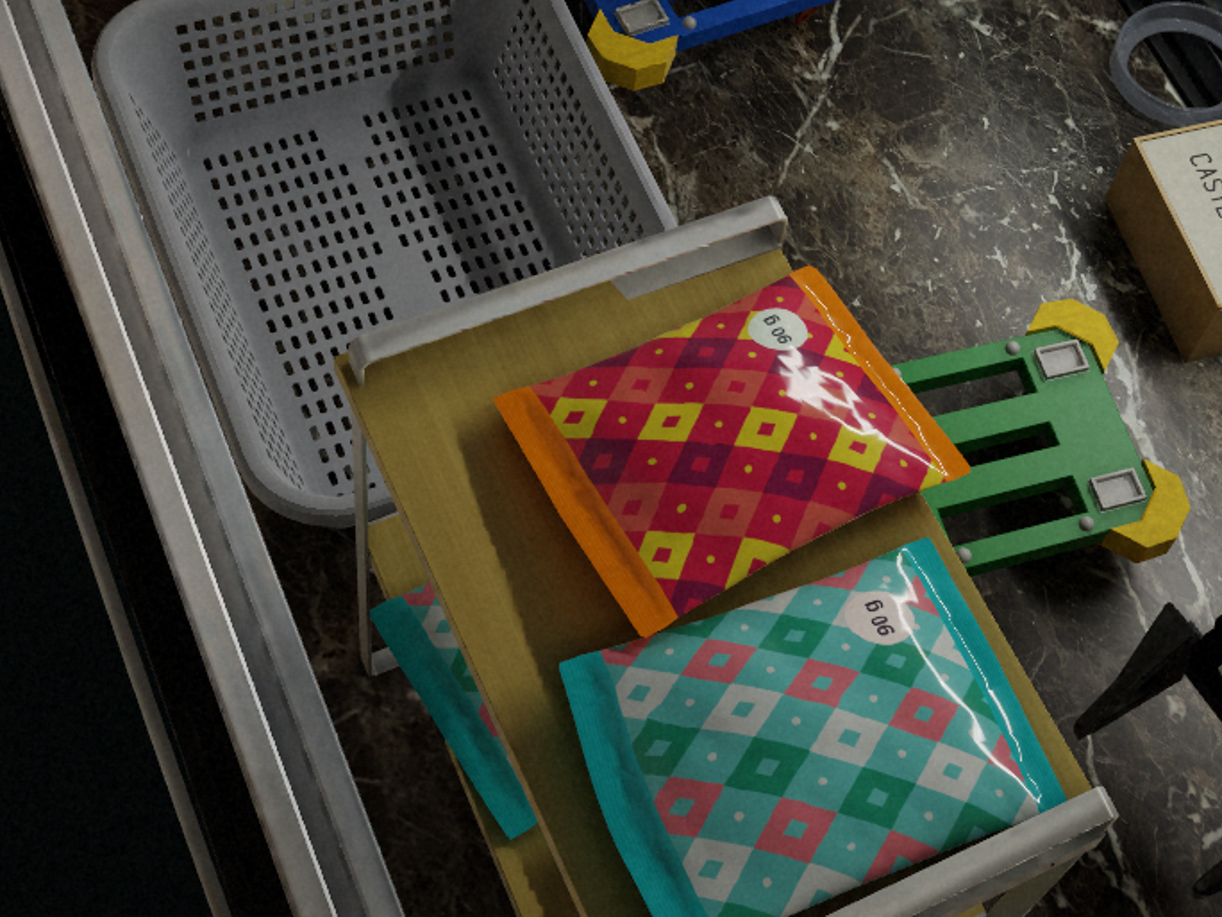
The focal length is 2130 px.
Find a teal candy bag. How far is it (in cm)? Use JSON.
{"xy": [888, 680], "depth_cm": 81.4}
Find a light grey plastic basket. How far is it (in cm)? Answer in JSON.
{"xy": [183, 233], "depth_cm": 117.2}
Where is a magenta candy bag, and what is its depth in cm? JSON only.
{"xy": [695, 437], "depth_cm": 85.3}
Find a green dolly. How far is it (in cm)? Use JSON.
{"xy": [1112, 513], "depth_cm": 121.8}
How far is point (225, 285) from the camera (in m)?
1.23
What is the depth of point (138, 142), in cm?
117.1
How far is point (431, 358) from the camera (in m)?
0.88
